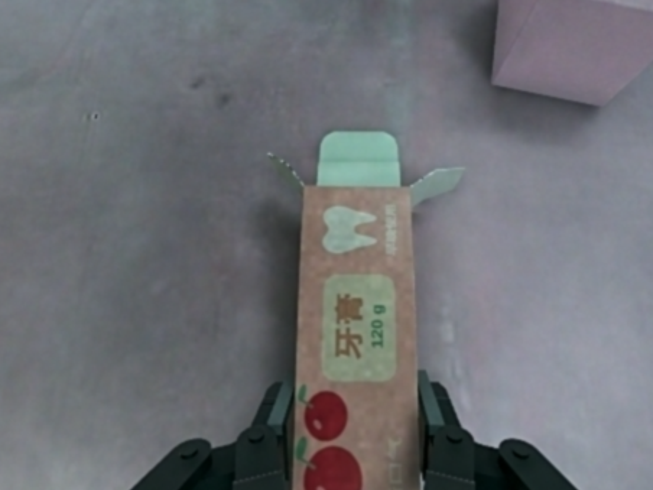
Q: How far back from the lens is the toothpaste box at (x=341, y=419)? A rough figure will do. Answer in a sentence.
A: The depth of the toothpaste box at (x=341, y=419) is 13 centimetres.
Q: Am I right that pixel (x=515, y=409) is closer to the camera than pixel (x=561, y=93), or not? Answer yes or no.
A: Yes.
Q: depth from camera for pixel (x=422, y=122)
A rough figure will do. Answer in a sentence.
A: By my estimate, pixel (x=422, y=122) is 20 centimetres from the camera.
